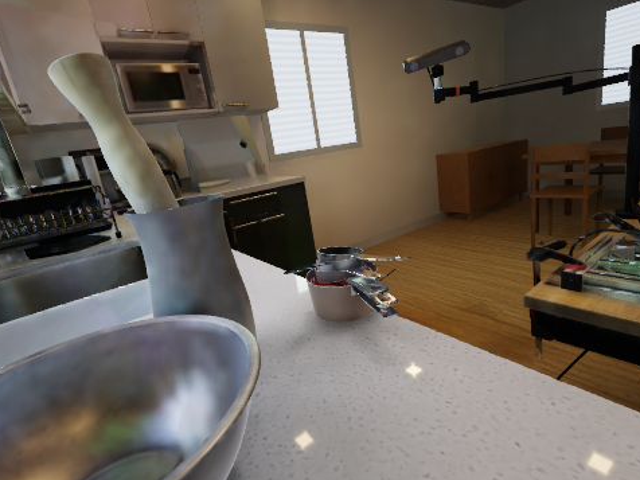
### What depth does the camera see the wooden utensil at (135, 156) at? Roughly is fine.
Maybe 30 centimetres.

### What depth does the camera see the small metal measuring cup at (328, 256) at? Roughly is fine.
Maybe 40 centimetres.

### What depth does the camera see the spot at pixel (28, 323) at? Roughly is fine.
Maybe 68 centimetres.

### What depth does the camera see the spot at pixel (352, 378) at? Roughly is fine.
Maybe 30 centimetres.

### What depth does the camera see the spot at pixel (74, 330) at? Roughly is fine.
Maybe 72 centimetres.

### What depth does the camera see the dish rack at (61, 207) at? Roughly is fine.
Maybe 136 centimetres.

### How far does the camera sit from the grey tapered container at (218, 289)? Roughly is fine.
30 centimetres or so.

